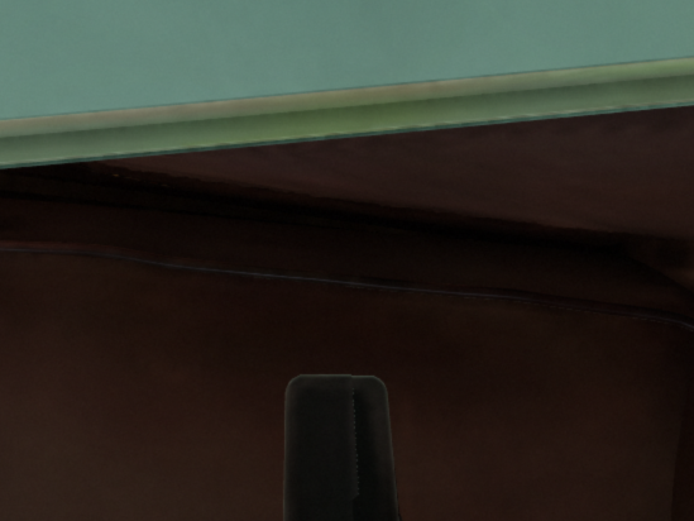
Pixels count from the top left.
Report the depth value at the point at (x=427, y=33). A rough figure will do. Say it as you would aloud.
Fourteen centimetres
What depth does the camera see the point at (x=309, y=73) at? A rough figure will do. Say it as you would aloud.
Fourteen centimetres
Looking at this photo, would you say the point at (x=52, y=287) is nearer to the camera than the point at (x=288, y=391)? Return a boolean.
False
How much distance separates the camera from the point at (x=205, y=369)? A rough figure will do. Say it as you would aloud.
Thirty-six centimetres
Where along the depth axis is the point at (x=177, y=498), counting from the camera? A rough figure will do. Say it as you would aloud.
Thirty-five centimetres
